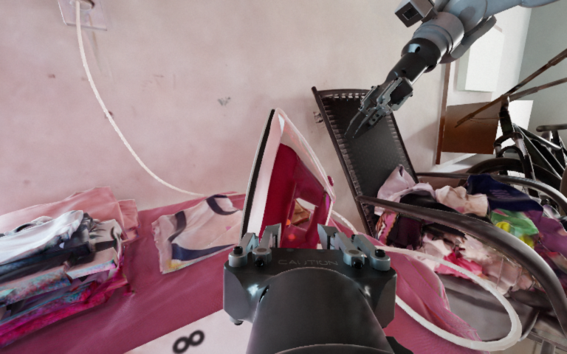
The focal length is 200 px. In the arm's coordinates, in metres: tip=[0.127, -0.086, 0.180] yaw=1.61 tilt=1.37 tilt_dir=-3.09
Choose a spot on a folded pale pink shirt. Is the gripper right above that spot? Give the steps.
Folded pale pink shirt: pixel (201, 227)
Going straight down, the gripper lands at: (303, 287)
Offset right in the picture ≈ -0.204 m
Offset up in the picture ≈ 0.177 m
Picture right, in the arm's axes = (cos(yaw), sin(yaw)) = (cos(1.61), sin(1.61)) = (-0.039, 0.999)
Picture up, in the arm's axes = (-sin(yaw), cos(yaw)) = (-0.999, -0.039)
Move = offset right × picture right + offset up × picture up = -0.204 × (-0.039, 0.999) + 0.177 × (-0.999, -0.039) = (-0.169, -0.211) m
New position = tip + move = (0.127, -0.086) + (-0.169, -0.211) = (-0.042, -0.297) m
Distance to move = √((-0.169)² + (-0.211)²) = 0.270 m
Lined up (within 0.02 m)? 0.270 ≥ 0.02, so no
